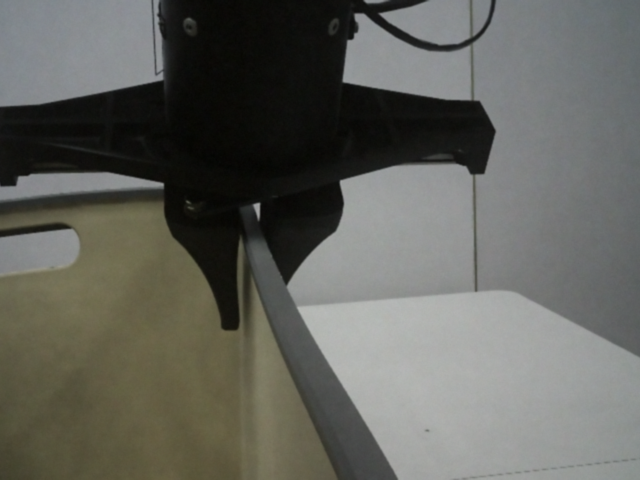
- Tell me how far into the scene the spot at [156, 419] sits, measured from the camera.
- 408 mm
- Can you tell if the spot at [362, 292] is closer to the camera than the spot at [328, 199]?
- No
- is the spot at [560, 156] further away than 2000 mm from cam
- No
